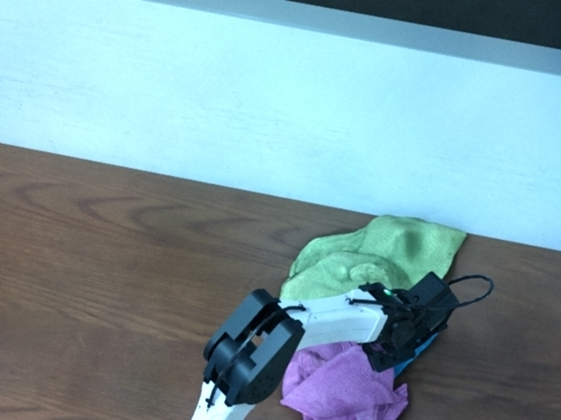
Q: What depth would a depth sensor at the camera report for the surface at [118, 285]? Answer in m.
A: It's 3.25 meters away.
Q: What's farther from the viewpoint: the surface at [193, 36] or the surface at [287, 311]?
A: The surface at [193, 36], by depth.
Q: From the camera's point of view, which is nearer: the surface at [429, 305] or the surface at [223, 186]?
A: The closer one is the surface at [429, 305].
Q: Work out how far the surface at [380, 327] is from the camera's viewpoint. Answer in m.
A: It's 2.77 meters away.
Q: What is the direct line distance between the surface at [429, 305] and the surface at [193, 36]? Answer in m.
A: I'd say 0.68 meters.
